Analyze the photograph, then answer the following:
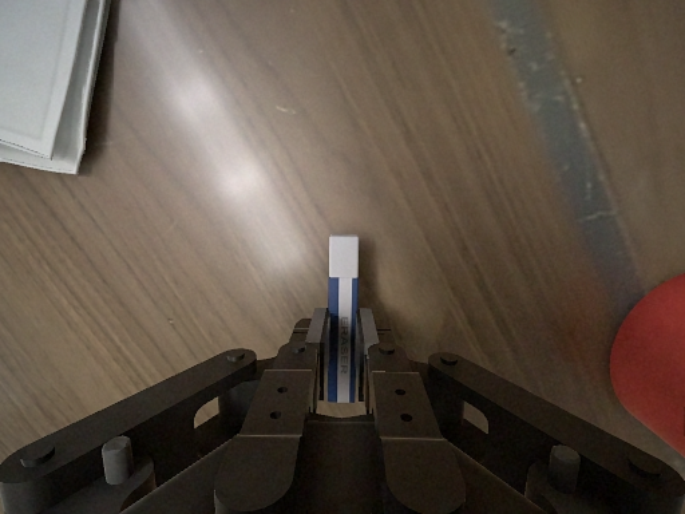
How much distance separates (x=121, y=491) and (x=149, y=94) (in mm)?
151

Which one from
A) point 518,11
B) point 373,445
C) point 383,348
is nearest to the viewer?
point 373,445

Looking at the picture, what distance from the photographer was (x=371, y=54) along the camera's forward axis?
152 millimetres

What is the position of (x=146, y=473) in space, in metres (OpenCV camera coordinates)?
(-0.041, 0.045, 0.074)

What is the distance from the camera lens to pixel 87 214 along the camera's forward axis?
16.7 centimetres

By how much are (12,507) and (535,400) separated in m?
0.11

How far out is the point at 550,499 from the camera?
0.07 metres

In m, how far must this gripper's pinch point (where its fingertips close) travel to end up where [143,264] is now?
0.10

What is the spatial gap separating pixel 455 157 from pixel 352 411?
0.452ft

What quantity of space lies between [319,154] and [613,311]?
0.16 m

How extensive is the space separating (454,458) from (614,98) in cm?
17.4

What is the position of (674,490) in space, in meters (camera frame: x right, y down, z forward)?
(0.059, 0.041, 0.063)

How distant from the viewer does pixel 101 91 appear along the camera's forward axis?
0.15 metres

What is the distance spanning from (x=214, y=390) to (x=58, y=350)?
0.14 meters

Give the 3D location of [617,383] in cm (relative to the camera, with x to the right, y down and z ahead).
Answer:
(13.7, 6.3, 17.8)

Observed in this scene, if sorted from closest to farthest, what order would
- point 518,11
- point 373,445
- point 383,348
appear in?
point 373,445
point 383,348
point 518,11

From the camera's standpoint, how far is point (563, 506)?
6.8cm

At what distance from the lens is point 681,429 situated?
0.472 feet

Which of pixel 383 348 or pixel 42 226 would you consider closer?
pixel 383 348

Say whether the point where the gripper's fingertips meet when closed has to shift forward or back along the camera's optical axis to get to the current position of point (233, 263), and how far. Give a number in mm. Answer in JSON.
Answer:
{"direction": "forward", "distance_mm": 20}

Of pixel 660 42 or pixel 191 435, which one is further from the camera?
pixel 660 42

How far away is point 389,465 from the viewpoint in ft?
0.19

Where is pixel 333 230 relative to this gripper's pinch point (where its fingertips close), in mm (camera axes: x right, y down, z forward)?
(-4, -46, 17)

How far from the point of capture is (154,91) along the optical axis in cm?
15.5

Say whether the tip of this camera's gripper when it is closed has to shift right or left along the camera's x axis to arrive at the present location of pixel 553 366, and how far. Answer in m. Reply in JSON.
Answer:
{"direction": "right", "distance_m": 0.108}

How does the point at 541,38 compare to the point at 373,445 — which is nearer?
the point at 373,445

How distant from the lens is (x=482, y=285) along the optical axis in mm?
174
